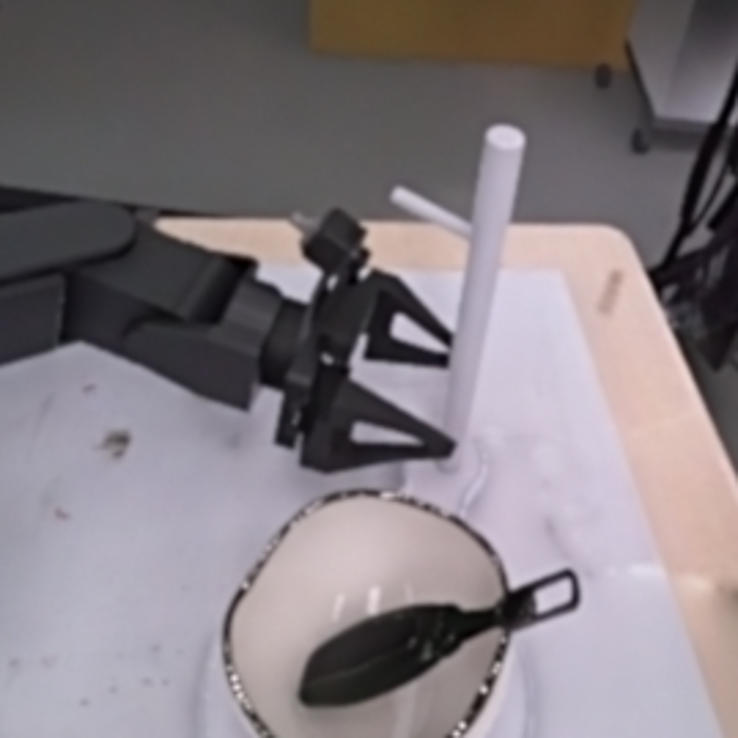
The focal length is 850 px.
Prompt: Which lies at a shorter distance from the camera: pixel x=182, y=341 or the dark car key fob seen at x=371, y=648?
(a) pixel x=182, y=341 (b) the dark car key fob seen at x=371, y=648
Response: (b)

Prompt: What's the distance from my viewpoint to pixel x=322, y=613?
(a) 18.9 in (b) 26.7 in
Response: (a)

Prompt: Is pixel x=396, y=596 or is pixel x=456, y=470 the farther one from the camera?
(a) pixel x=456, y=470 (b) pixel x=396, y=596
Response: (a)

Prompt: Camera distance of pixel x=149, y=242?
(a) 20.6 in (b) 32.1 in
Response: (a)

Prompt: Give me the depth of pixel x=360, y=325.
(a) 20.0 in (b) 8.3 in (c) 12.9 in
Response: (a)

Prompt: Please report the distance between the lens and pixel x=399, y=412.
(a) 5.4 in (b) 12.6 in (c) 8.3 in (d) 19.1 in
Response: (d)

